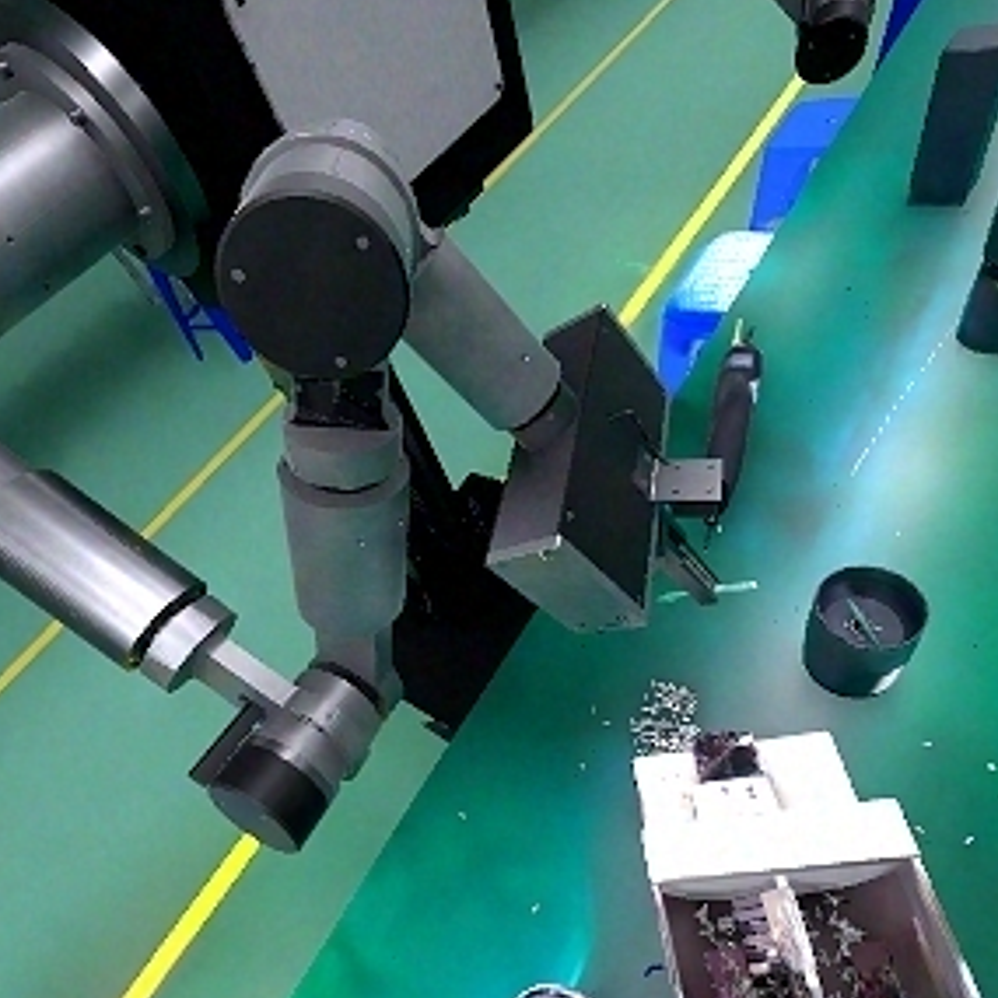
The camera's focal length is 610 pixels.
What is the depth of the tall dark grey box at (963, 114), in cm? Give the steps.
Physical span ≈ 7.4 cm
Endpoints: (928, 103), (993, 124)
Apparent span = √((993 - 928)² + (124 - 103)²) = 68 px
Distance = focal length · physical span / apparent span = 610 · 7.4 / 68 = 66.4 cm
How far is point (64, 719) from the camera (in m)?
1.77
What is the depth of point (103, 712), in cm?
174.1
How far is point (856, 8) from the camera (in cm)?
58.0
